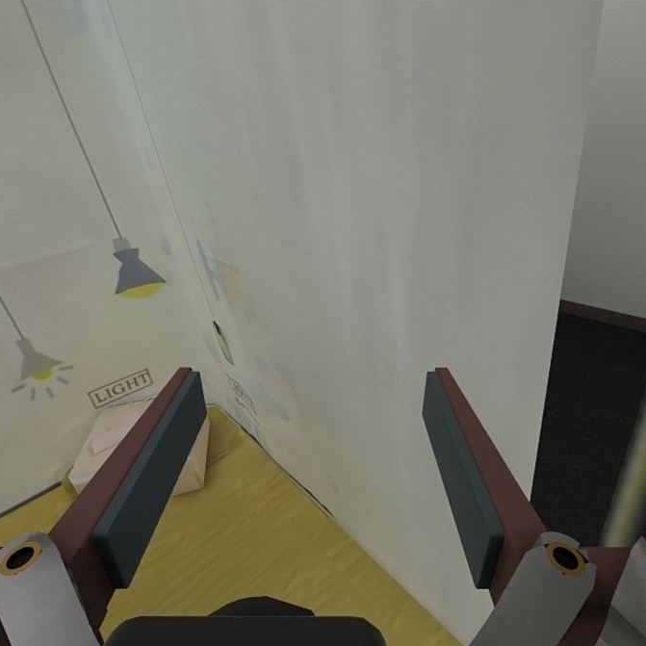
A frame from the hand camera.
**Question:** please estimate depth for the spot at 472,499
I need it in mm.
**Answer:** About 88 millimeters from the camera.

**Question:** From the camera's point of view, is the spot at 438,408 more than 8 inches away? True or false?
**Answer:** false

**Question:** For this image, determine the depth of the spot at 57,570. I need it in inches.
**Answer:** Somewhere near 2.7 inches.

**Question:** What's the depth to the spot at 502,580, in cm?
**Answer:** Estimated at 8.0 centimeters.

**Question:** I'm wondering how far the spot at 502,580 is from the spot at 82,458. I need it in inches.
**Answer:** It's about 25.6 inches.

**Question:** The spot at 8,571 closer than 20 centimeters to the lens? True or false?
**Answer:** true

